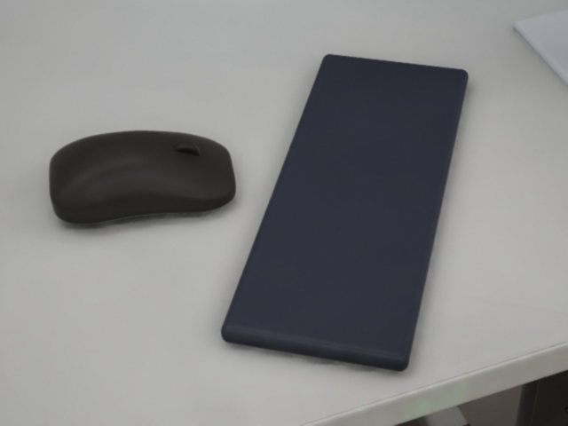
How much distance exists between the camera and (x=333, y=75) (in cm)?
74.2

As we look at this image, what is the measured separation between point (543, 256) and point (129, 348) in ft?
0.778

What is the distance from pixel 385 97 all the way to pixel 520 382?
0.220m

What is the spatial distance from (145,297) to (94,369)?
5.5 centimetres

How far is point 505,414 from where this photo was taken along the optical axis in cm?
158.4

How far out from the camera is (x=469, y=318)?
597 millimetres

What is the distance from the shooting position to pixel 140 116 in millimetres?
735

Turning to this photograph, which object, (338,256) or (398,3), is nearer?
(338,256)

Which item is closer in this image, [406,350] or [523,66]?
[406,350]

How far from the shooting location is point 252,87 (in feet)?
2.478

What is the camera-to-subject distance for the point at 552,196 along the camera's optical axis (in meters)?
0.665

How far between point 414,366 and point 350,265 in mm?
70

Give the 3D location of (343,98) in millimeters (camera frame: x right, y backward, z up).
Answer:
(38, -723, 74)

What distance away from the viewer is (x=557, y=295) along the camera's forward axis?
606mm

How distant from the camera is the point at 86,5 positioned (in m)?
0.837

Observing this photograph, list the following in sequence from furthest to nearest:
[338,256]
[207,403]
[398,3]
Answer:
[398,3] → [338,256] → [207,403]

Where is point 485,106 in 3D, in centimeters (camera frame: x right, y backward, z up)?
(13.2, -73.2, 7.0)
